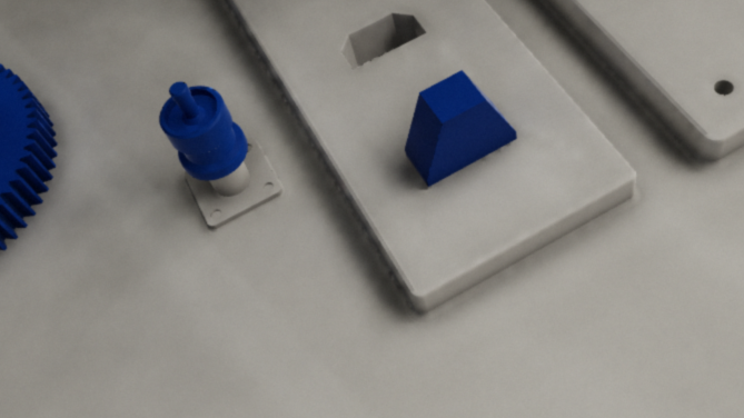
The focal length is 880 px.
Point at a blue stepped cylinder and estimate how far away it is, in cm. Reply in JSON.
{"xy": [208, 120], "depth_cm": 17.2}
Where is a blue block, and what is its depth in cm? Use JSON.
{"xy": [446, 126], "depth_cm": 16.4}
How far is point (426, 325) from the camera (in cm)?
16.9
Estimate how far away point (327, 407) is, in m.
0.163
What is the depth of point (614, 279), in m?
0.168
